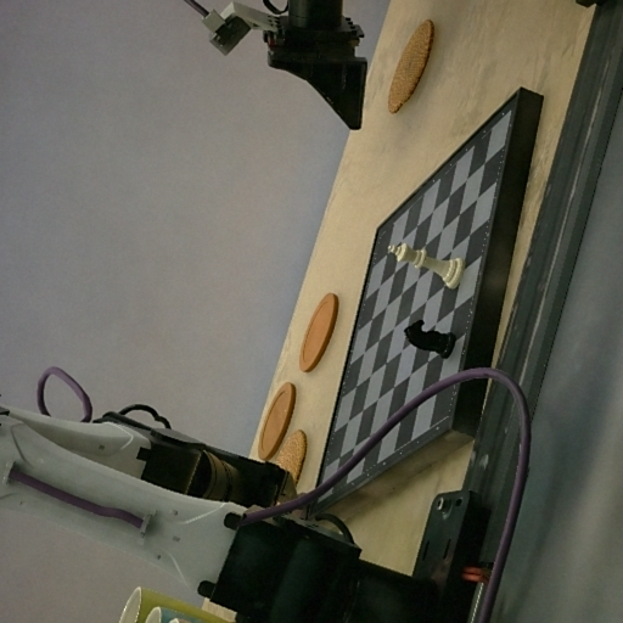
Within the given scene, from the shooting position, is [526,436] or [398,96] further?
[398,96]

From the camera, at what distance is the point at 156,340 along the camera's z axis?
1.988 m

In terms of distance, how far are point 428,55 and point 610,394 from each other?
81.8 centimetres

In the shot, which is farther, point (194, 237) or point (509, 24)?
point (194, 237)

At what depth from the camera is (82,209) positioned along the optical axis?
1.985 metres

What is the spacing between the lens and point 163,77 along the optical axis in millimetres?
2040

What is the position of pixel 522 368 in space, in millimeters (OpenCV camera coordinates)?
(155, 42, 1247)

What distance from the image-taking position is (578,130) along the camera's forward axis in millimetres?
1312

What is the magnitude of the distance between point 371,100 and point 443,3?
0.636 ft

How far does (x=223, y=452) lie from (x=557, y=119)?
18.43 inches

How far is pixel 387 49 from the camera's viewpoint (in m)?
2.027

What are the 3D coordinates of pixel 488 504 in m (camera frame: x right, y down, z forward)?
(0.127, 0.138, 1.215)

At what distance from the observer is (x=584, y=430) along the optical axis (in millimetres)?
1098

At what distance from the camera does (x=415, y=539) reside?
1.340 m

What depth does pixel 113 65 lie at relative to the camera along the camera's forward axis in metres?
2.023

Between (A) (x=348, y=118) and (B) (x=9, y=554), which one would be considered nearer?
(A) (x=348, y=118)

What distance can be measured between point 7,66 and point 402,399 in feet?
2.604

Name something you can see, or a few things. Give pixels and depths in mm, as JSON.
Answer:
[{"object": "light brown wooden coaster", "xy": [313, 355], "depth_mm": 1820}]
